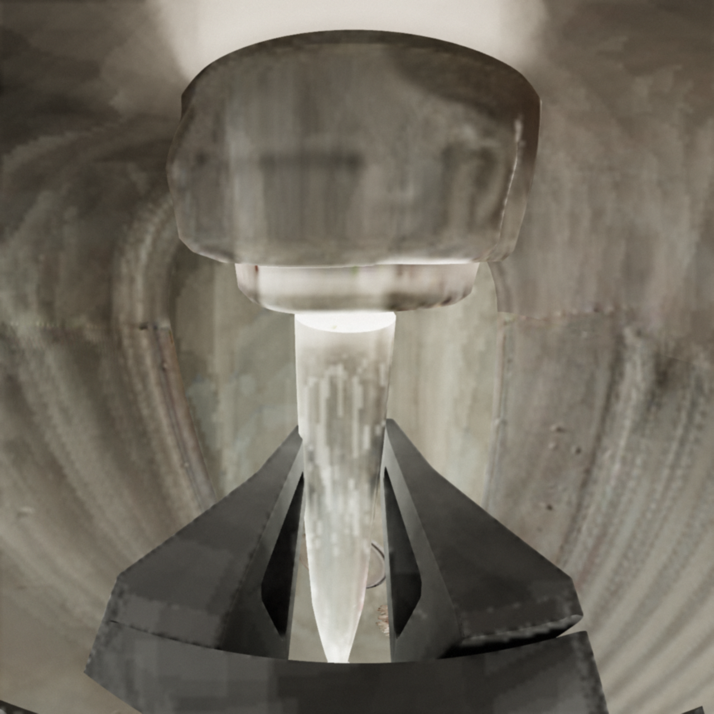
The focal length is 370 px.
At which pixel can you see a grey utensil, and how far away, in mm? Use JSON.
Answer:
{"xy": [359, 121], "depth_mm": 42}

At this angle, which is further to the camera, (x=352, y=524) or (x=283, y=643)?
(x=352, y=524)

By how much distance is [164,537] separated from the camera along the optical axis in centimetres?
20.3

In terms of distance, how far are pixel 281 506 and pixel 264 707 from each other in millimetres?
45

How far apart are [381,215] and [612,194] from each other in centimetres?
8.9

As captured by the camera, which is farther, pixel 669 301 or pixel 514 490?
pixel 514 490

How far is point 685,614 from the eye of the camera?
0.08 meters

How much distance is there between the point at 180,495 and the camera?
22.0 centimetres

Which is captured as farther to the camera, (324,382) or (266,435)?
(266,435)

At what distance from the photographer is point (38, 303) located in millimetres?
119

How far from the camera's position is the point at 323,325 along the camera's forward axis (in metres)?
0.08

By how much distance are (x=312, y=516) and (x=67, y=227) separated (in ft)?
0.49

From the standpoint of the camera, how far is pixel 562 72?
62 millimetres

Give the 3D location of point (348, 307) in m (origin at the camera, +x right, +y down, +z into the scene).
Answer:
(-0.001, -0.009, 0.063)

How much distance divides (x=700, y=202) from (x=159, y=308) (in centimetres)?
24.2

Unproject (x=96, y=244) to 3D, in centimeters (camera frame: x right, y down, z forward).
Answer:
(-12.4, -5.3, 13.9)

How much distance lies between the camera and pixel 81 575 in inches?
5.21

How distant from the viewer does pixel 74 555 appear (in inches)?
5.19
